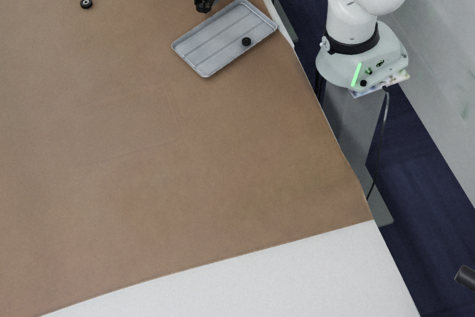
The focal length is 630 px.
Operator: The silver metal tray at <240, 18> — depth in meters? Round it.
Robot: 1.6 m
